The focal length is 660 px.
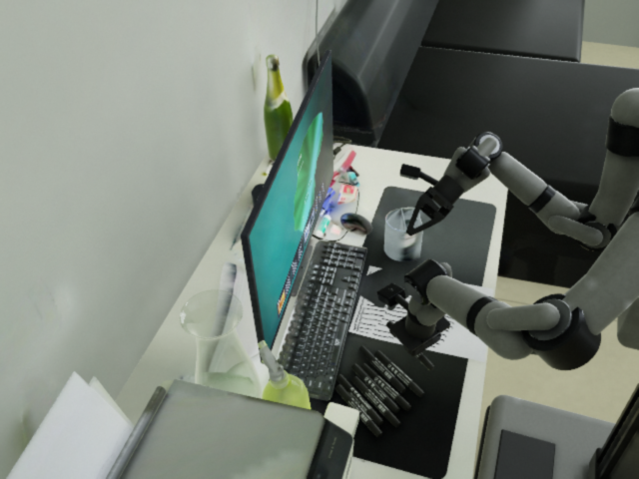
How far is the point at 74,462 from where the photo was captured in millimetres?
1038

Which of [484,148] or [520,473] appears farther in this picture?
[520,473]

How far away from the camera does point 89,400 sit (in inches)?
42.32

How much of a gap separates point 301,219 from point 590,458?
109.3cm

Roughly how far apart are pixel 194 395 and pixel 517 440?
3.500 feet

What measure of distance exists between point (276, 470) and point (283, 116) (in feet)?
3.341

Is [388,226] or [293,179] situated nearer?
[293,179]

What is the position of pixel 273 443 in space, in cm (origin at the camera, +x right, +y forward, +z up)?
(-7.9, 111.0, -34.5)

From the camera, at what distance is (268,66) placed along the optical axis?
1719 mm

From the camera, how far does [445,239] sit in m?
1.659

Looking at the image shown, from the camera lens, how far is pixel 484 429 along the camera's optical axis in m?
1.985

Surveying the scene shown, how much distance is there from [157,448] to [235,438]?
0.131m

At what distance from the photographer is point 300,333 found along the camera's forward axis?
1.438m

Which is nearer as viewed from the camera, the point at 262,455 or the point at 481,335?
the point at 481,335

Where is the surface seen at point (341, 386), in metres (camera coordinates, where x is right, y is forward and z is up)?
(0.046, 1.343, -0.301)

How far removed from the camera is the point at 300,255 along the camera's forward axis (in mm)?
1462

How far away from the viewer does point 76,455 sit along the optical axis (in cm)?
104.3
